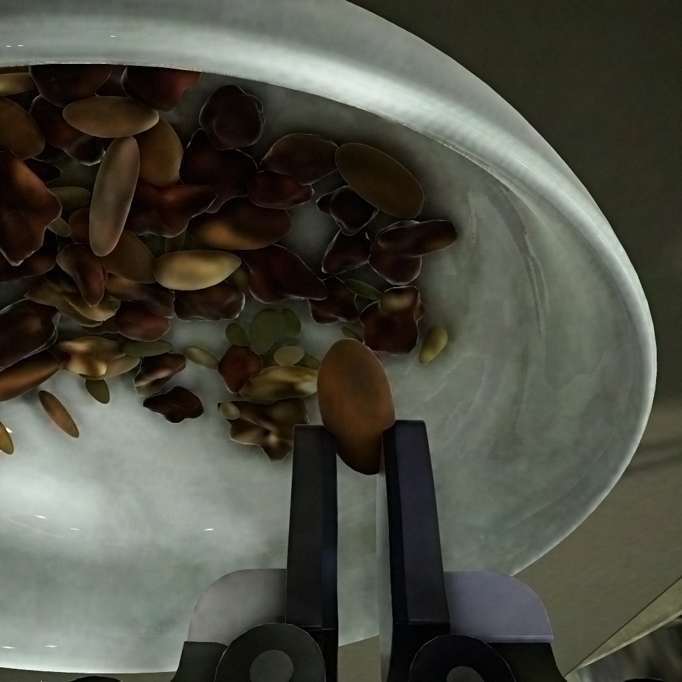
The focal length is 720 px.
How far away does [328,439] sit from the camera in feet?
0.365

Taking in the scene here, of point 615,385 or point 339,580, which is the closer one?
point 615,385

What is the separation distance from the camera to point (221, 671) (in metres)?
0.080

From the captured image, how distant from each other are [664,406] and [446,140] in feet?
0.664

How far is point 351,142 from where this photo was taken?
136mm

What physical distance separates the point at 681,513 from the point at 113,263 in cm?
26.9

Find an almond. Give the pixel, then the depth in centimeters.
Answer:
(350,417), 10.9 centimeters

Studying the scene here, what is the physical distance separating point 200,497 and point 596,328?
122 mm

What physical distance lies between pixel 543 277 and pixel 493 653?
0.072 m

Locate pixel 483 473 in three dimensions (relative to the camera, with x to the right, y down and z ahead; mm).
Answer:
(33, 30, 166)

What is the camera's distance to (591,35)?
0.473 feet

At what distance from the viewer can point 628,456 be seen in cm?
12.7

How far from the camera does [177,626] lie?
0.181 m

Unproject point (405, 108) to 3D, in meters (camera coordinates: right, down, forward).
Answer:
(0.006, -0.023, 0.071)

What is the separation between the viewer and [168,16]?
0.066m

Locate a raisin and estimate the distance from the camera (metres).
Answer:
(219, 170), 0.135 metres

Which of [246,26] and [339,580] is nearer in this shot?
[246,26]

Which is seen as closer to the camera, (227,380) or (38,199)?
(38,199)

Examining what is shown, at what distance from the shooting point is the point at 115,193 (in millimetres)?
124
